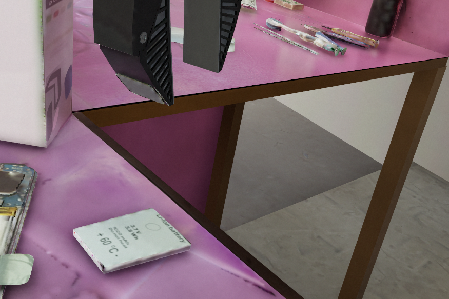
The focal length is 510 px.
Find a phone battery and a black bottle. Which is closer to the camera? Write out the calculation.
Phone battery: pixel (135, 242), depth ≈ 27.2 cm
Black bottle: pixel (385, 2), depth ≈ 90.5 cm
Compare the depths: 27.2 < 90.5
Closer: phone battery
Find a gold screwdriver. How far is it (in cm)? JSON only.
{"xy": [369, 40], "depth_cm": 84.6}
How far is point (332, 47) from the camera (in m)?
0.746
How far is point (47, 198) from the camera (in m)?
0.303
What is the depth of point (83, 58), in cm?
53.5
